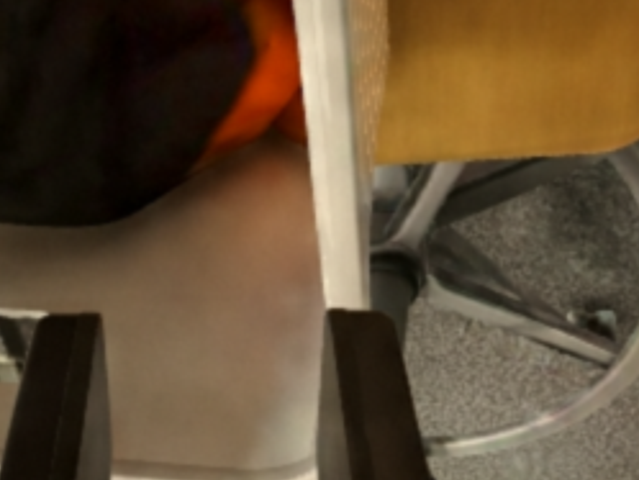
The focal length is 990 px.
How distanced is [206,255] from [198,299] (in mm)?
17

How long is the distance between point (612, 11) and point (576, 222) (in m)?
0.893

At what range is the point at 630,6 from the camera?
1.030 ft

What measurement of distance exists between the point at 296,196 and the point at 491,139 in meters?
0.092

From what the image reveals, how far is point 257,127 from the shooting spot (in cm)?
29.5

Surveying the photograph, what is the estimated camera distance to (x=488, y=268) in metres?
1.064

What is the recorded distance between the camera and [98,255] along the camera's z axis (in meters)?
0.277

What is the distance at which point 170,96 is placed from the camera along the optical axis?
0.848 feet

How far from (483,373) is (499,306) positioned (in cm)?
43.7

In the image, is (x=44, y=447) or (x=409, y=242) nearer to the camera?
(x=44, y=447)

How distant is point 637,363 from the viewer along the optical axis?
94.4 centimetres

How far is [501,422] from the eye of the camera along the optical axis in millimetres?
1421

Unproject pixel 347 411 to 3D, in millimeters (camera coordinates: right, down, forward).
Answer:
(2, 14, 82)

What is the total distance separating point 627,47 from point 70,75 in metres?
0.175

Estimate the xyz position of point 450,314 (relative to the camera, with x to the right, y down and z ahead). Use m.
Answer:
(0.167, 0.097, 1.303)

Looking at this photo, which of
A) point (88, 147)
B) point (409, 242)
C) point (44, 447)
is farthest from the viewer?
point (409, 242)

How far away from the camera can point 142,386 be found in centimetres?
23.7

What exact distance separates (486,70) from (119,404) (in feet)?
0.559

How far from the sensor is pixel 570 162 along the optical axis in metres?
0.961

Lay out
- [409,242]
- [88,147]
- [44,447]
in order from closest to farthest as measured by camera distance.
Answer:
[44,447]
[88,147]
[409,242]

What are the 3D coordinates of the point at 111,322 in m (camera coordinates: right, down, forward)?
(-0.054, 0.021, 0.255)

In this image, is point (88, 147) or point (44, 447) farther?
point (88, 147)
